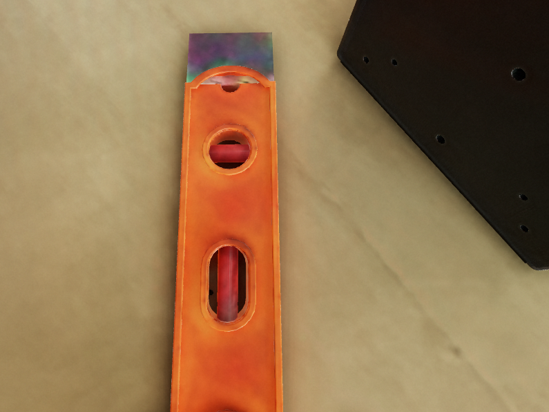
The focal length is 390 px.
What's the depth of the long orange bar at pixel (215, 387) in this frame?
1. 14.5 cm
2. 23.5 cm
1
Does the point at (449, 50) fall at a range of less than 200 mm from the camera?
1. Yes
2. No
1
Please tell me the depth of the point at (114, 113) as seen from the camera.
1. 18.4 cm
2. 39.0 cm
1
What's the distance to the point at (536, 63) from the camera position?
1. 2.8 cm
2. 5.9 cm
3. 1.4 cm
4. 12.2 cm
4
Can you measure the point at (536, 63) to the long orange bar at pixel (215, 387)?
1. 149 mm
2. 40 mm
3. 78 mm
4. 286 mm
1
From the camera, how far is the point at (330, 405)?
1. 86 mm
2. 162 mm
2
